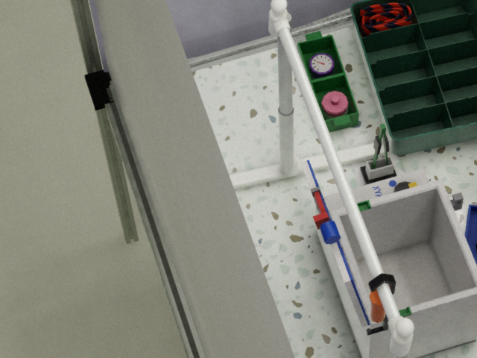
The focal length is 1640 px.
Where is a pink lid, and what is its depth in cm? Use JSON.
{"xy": [337, 102], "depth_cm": 299.5}
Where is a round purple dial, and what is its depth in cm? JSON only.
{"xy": [324, 61], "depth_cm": 306.0}
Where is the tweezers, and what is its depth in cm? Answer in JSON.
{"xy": [386, 150], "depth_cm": 286.9}
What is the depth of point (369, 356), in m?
2.72
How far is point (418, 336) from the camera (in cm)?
270.8
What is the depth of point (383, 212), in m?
2.74
